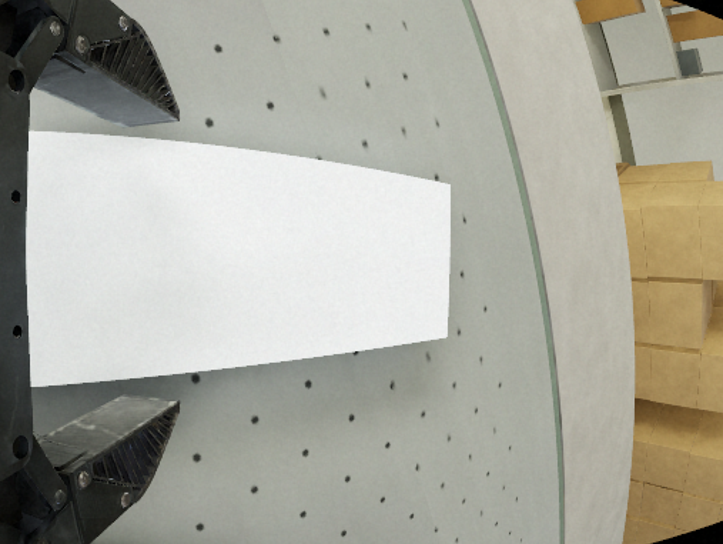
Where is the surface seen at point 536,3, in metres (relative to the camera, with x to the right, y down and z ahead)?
(0.219, -0.328, 0.475)

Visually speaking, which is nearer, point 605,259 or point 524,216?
point 524,216

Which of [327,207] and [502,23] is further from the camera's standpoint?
[502,23]

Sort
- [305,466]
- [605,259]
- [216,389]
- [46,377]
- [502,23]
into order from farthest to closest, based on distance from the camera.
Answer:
[605,259]
[502,23]
[305,466]
[216,389]
[46,377]

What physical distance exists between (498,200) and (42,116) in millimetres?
354

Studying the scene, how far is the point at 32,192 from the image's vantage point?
0.145 meters

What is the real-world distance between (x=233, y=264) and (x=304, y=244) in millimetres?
40

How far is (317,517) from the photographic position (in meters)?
0.278

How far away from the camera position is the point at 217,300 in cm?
19.9

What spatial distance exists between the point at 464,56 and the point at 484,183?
0.374ft

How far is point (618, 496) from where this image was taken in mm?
762

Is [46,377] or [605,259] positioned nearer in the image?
[46,377]

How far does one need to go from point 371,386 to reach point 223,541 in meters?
0.140

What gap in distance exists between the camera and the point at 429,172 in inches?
13.32

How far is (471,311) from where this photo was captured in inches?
14.77

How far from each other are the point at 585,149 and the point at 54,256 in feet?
1.933

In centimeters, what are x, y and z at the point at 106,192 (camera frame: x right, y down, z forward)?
(-10.3, -3.3, 16.5)

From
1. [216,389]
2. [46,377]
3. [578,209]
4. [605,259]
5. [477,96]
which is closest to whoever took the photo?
[46,377]

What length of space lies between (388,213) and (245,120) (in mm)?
97

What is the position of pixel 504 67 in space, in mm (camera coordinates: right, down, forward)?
(143, -202, 415)

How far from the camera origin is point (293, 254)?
22.5 cm

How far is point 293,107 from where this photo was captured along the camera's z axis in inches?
10.25

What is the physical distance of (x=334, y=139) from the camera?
28.0 cm
